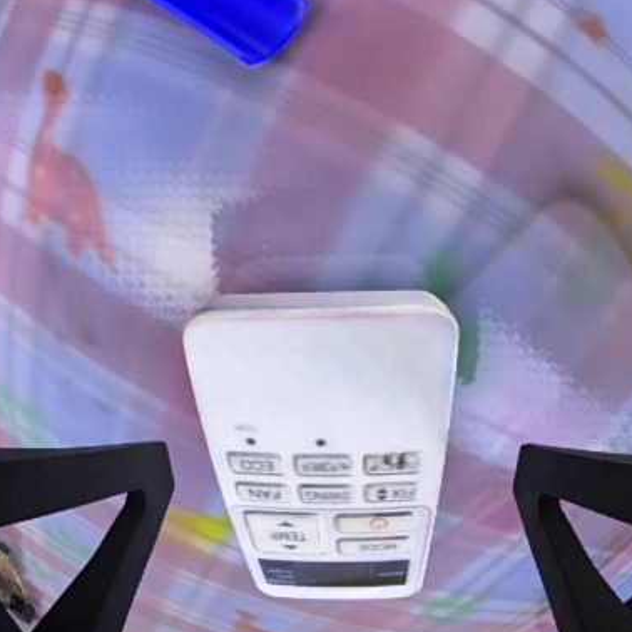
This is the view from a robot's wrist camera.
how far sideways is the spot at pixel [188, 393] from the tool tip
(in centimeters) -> 4.7 centimeters to the left, roughly.
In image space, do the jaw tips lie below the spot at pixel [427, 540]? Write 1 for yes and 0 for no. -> 0.
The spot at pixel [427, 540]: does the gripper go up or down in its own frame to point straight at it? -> To aim directly at the spot at pixel [427, 540], the end effector must shift, in its own frame, down.
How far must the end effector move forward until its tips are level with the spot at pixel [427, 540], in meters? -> 0.009 meters or so.
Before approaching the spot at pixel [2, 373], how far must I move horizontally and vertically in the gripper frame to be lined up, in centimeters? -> Shift 13.8 centimeters to the left and 1.0 centimeters up.
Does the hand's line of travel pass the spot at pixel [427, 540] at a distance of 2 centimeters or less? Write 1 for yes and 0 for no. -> 0
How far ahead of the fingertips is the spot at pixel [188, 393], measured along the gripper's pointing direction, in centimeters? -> Around 2.3 centimeters forward.
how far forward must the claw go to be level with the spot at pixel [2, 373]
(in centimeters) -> 2.3 centimeters or so.
